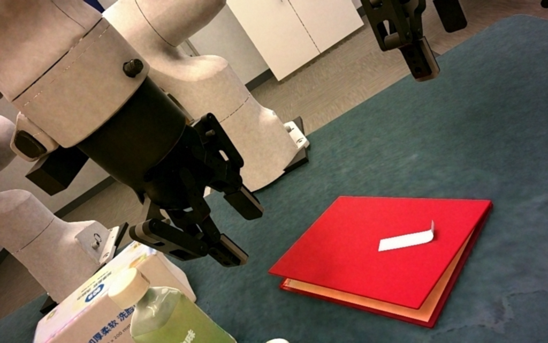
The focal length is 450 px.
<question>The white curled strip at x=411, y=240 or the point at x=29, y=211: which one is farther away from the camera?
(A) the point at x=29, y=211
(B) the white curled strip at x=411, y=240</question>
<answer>A</answer>
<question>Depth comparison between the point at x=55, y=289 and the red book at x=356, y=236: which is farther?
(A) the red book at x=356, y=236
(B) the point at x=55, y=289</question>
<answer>B</answer>
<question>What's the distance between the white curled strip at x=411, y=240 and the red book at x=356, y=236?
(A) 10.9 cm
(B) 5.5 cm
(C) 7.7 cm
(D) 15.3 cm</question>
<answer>C</answer>
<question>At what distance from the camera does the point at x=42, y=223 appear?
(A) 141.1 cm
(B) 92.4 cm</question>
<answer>B</answer>
